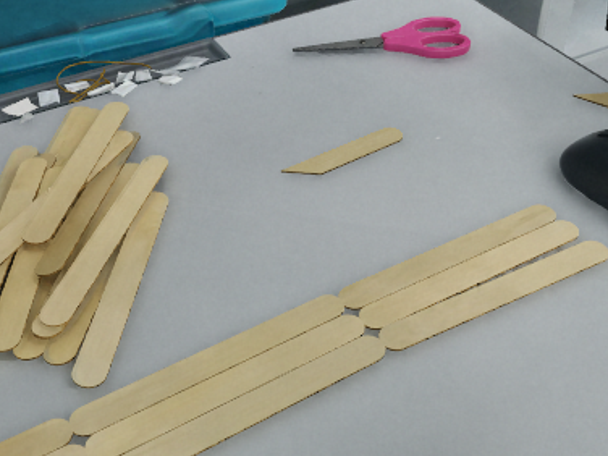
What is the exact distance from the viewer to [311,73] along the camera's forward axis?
0.619 m

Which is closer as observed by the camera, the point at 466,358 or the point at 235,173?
the point at 466,358

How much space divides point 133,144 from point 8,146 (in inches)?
3.50

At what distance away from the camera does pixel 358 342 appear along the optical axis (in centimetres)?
41.6

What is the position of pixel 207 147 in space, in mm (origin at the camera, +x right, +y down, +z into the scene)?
(-65, -54, 550)

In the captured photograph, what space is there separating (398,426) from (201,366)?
0.103 m

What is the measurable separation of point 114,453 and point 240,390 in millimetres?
65

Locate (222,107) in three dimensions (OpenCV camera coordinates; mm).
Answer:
(-59, -87, 586)

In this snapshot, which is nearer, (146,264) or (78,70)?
(146,264)

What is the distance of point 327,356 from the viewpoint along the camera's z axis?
1.344 feet

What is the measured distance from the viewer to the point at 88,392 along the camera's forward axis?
1.313 feet

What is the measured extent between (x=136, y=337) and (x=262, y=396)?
0.080 meters

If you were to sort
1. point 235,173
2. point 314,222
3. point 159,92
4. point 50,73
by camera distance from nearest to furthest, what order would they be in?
1. point 314,222
2. point 235,173
3. point 159,92
4. point 50,73

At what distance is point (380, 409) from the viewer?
0.389 meters

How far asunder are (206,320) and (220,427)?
7.1cm

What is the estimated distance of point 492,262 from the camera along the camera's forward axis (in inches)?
18.01

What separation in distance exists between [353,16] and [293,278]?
31.4 centimetres

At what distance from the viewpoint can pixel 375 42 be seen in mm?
641

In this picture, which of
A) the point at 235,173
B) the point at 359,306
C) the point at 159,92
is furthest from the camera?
the point at 159,92

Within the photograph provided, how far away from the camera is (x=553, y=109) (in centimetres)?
57.7

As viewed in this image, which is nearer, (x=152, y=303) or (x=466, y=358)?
(x=466, y=358)

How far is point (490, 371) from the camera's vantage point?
1.327ft

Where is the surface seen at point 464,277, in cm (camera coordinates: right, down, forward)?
(9.0, 2.8, 44.9)
